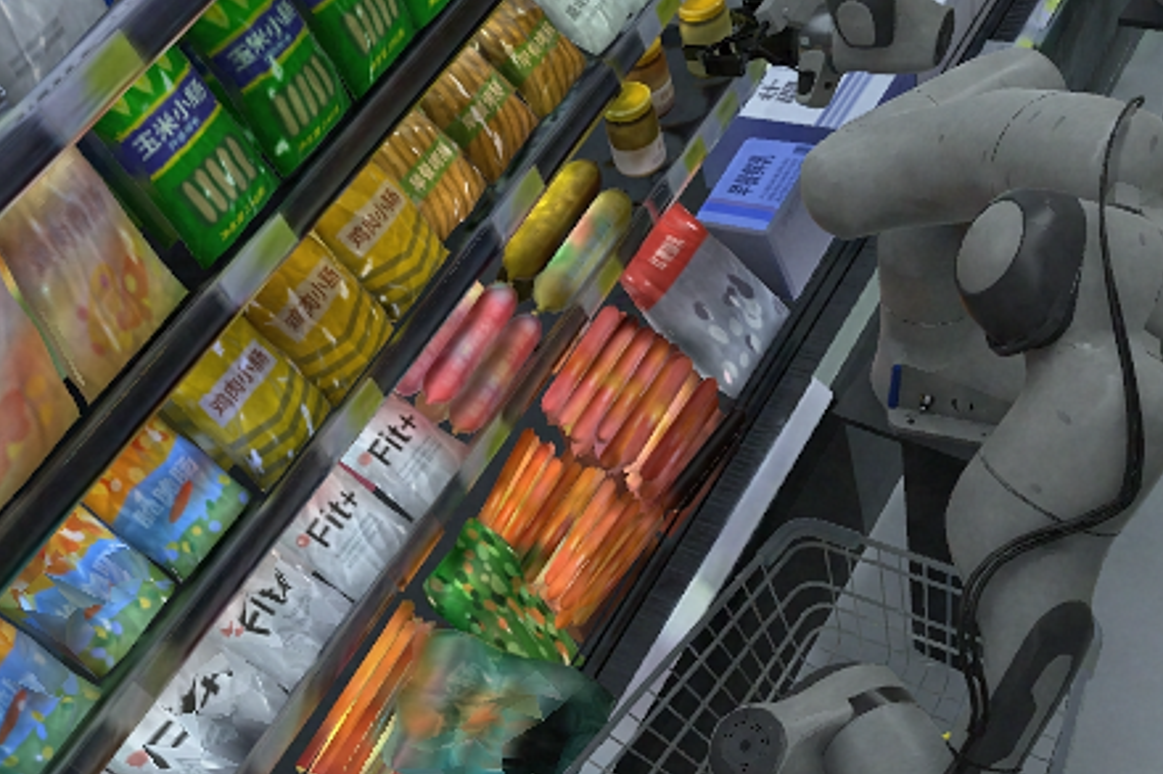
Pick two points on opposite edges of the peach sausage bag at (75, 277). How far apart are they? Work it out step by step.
Real span ≈ 11.2 cm
Opposite edges: (31, 311), (137, 231)
Span in the image = √((137 - 31)² + (311 - 231)²) = 133 px
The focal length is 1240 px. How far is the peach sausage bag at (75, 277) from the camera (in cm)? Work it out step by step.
Distance = focal length · real span / span in the image = 1240 · 11.2 / 133 = 104.4 cm
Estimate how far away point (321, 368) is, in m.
1.242
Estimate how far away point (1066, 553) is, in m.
0.863
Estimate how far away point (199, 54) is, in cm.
104.3
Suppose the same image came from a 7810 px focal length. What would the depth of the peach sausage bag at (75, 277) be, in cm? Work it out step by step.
Distance = focal length · real span / span in the image = 7810 · 11.2 / 133 = 657.7 cm
